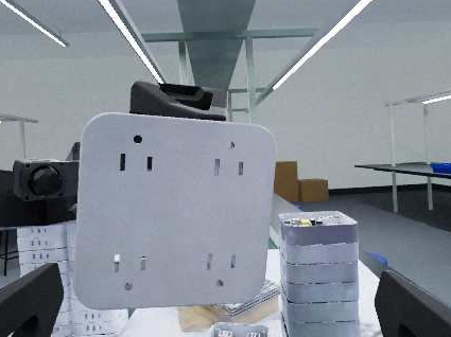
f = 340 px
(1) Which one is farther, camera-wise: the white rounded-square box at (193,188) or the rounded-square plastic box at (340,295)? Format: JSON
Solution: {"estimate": "rounded-square plastic box"}
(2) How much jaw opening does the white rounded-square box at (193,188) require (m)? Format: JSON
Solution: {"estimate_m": 0.093}
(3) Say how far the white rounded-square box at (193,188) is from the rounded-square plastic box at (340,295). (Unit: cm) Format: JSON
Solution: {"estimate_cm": 35.8}
